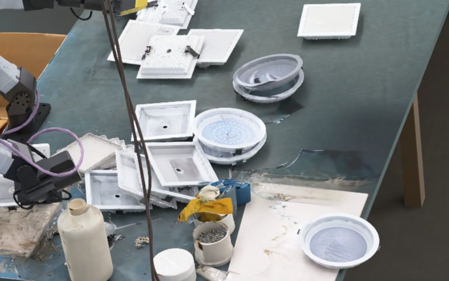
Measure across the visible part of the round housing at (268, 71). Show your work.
Actual size: about 17.1 cm
Endpoints: (233, 81), (302, 63)
Size in the image = sqrt((302 - 233)^2 + (81 - 63)^2) = 71 px
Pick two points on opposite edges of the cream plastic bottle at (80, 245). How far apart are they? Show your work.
Actual size: about 9.6 cm
Endpoints: (63, 249), (107, 240)
Size in the image = sqrt((107 - 63)^2 + (249 - 240)^2) = 45 px
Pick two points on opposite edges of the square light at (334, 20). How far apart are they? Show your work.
Actual size: about 15.4 cm
Endpoints: (298, 22), (359, 20)
Size in the image = sqrt((359 - 298)^2 + (22 - 20)^2) = 61 px
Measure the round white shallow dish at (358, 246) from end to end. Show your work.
Actual size: about 17.1 cm
Endpoints: (301, 248), (376, 233)
Size in the image = sqrt((376 - 301)^2 + (248 - 233)^2) = 76 px
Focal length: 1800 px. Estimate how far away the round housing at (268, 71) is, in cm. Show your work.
Distance from the camera = focal length * actual size / size in the image = 1800 * 17.1 / 71 = 433.5 cm
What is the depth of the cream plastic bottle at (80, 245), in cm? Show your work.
Distance from the camera = focal length * actual size / size in the image = 1800 * 9.6 / 45 = 384.0 cm
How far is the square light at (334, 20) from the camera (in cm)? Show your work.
Distance from the camera = focal length * actual size / size in the image = 1800 * 15.4 / 61 = 454.4 cm
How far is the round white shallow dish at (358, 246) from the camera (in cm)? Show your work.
Distance from the camera = focal length * actual size / size in the image = 1800 * 17.1 / 76 = 405.0 cm
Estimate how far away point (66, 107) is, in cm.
445.2
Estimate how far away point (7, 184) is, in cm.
407.9
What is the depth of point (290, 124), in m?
4.275
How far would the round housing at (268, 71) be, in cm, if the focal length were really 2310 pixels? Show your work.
Distance from the camera = focal length * actual size / size in the image = 2310 * 17.1 / 71 = 556.4 cm
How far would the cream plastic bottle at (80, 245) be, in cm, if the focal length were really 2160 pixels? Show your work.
Distance from the camera = focal length * actual size / size in the image = 2160 * 9.6 / 45 = 460.8 cm
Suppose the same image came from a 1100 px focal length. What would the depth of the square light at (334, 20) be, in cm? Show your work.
Distance from the camera = focal length * actual size / size in the image = 1100 * 15.4 / 61 = 277.7 cm
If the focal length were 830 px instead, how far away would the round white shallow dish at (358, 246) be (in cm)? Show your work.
Distance from the camera = focal length * actual size / size in the image = 830 * 17.1 / 76 = 186.8 cm
